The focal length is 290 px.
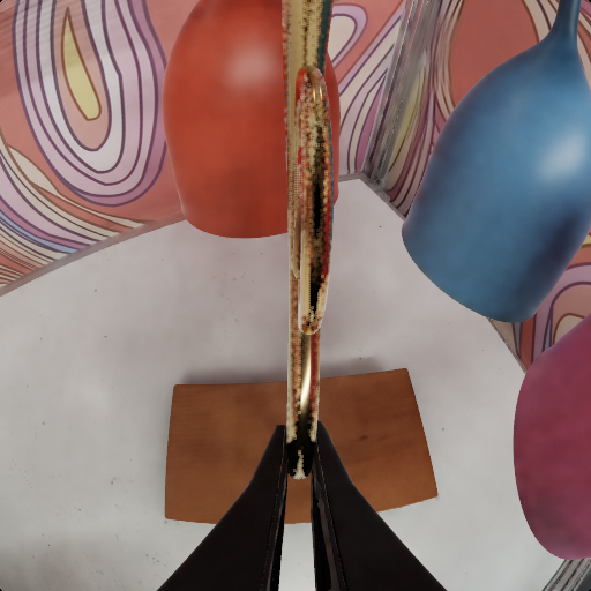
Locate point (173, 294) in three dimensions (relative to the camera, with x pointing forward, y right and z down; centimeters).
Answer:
(30.8, -14.0, -0.1)

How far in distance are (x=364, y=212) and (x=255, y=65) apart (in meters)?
0.377

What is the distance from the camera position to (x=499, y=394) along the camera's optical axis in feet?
0.889

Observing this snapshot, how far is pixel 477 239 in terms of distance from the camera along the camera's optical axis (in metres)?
0.084

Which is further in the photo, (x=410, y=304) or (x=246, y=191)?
(x=410, y=304)

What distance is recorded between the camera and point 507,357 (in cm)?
30.0

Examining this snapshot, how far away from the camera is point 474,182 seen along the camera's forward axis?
0.251ft

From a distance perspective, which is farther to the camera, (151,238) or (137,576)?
(151,238)

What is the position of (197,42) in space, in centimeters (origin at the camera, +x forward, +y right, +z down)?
(6.4, -3.2, -8.3)

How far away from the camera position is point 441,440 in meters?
0.241

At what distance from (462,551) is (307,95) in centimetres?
35.3

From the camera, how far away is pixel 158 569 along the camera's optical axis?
148 millimetres

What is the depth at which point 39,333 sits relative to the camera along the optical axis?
256mm

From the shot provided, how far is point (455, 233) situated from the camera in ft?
0.296

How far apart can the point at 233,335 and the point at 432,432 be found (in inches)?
9.02

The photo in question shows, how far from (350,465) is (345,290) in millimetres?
200

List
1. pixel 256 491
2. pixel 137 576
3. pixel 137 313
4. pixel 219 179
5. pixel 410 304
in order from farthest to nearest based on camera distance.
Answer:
pixel 410 304 → pixel 137 313 → pixel 137 576 → pixel 219 179 → pixel 256 491
